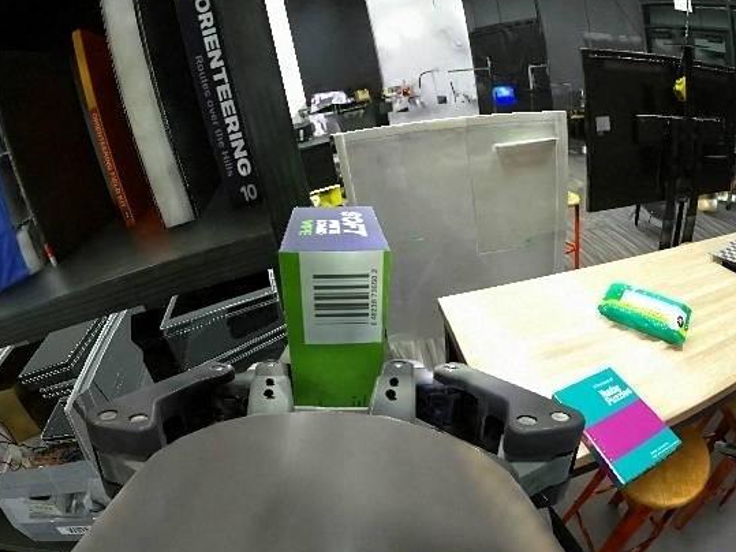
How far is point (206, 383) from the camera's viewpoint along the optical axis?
11.3 centimetres

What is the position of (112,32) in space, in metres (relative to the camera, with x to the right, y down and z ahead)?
(-0.192, -0.191, 0.203)

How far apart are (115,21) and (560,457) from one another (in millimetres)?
362

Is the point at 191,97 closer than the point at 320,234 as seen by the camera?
No

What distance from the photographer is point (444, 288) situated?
1999 millimetres

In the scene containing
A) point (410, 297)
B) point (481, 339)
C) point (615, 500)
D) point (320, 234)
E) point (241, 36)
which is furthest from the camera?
point (410, 297)

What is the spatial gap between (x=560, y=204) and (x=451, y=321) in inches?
45.91

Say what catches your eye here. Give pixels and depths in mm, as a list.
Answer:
- white binder (175, 164): 263 mm
- thin dark book (71, 172): 312 mm

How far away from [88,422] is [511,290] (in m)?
1.071

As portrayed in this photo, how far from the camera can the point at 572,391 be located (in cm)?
64.4

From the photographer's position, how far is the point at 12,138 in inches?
8.62

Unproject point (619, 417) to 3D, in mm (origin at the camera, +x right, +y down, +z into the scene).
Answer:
(465, 253, 560)

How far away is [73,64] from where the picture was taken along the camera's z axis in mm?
390

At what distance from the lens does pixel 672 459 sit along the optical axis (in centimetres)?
71.6

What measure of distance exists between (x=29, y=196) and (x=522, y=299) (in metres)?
1.046

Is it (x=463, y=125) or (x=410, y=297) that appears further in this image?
(x=410, y=297)

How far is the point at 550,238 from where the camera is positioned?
5.967 feet

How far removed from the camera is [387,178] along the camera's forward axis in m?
1.732
